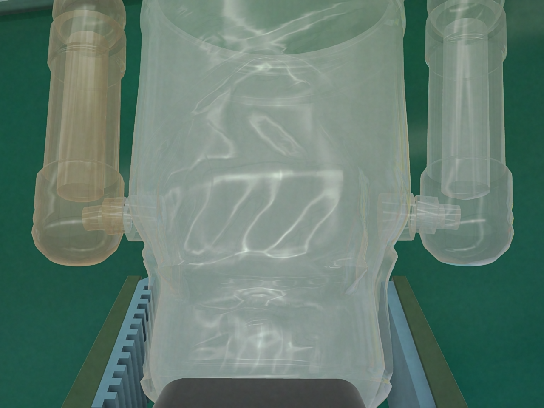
So how far away from us is point (425, 358) in this picture? Answer: 12.5 centimetres
Quick one: point (281, 399) or point (102, 340), which is farther out from the camera? Answer: Point (102, 340)
distance from camera to point (17, 109)? Answer: 29.0 centimetres
So is point (74, 314) further from the camera than 40 centimetres, would you say? Write 1 for yes and 0 for no. Answer: 0
Taking 31 centimetres as the threshold, is point (526, 352) beyond it from the camera? Write 1 for yes and 0 for no. Answer: 0
I'd like to know the distance between point (526, 352) and point (74, 314). Answer: 17.6 centimetres
I need to know: is point (532, 353) over 10 centimetres from the camera? Write 1 for yes and 0 for no. Answer: 1
Find the distance between point (425, 358) and point (102, 340). Answer: 7.0 centimetres
